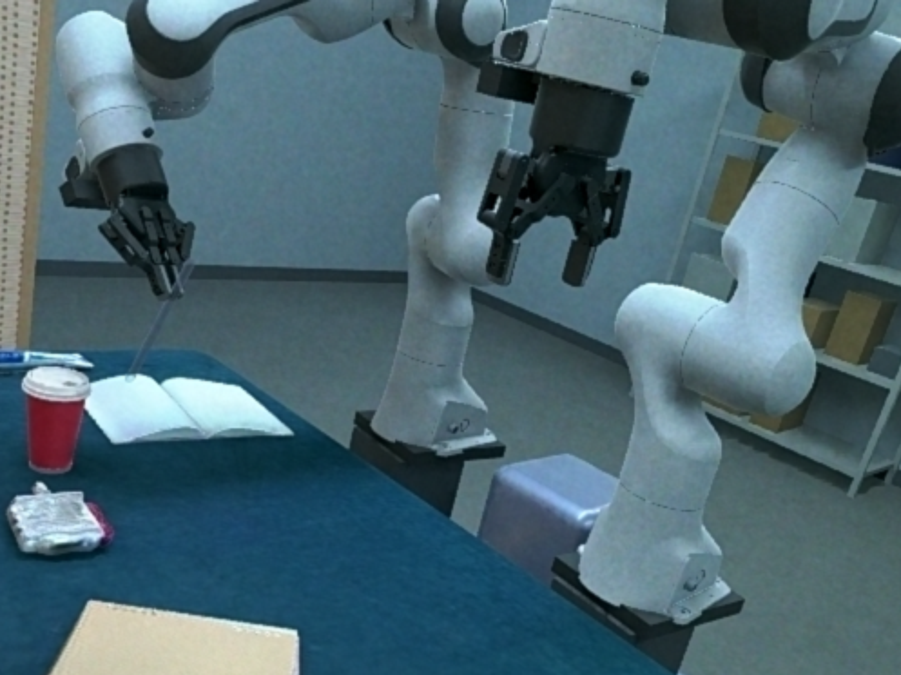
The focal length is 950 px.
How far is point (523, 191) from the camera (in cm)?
76.8
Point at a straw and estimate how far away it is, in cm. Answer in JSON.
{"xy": [140, 358], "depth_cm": 116.3}
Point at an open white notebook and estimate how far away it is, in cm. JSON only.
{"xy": [135, 418], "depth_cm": 141.1}
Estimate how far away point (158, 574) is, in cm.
106.0
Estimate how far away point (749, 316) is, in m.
1.069
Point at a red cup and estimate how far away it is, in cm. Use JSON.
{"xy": [46, 434], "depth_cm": 119.4}
